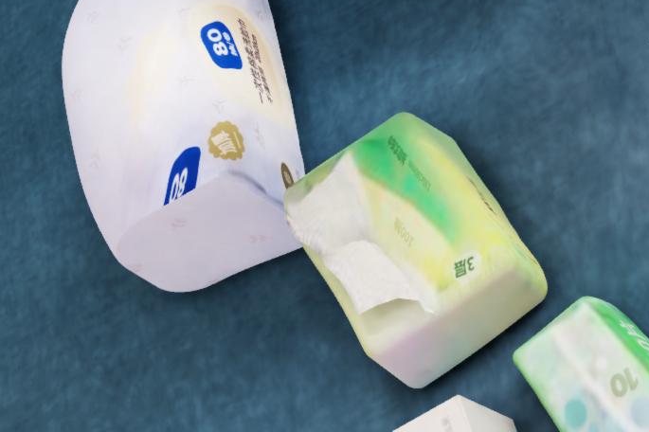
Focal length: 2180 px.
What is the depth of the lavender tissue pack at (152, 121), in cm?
138.5
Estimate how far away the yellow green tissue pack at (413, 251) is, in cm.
126.6
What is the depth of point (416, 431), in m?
1.151
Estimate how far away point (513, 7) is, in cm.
129.6
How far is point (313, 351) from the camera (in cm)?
128.9
